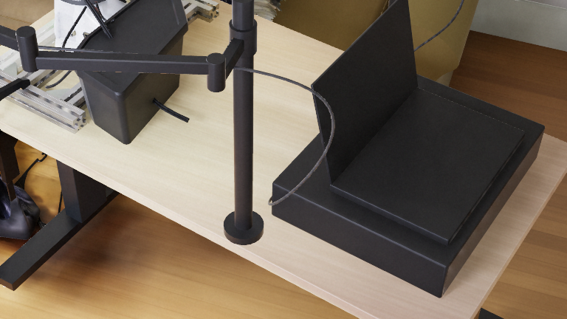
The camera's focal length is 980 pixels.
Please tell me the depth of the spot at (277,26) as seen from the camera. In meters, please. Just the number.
2.30

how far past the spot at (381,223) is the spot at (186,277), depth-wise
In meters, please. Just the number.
0.95

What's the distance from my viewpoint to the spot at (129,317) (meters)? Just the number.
2.58

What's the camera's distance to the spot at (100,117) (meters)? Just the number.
2.00

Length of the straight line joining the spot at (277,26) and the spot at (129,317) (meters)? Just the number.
0.87

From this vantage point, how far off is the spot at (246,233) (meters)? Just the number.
1.81

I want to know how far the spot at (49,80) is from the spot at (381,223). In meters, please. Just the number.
0.84

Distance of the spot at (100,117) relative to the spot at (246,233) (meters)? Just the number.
0.42

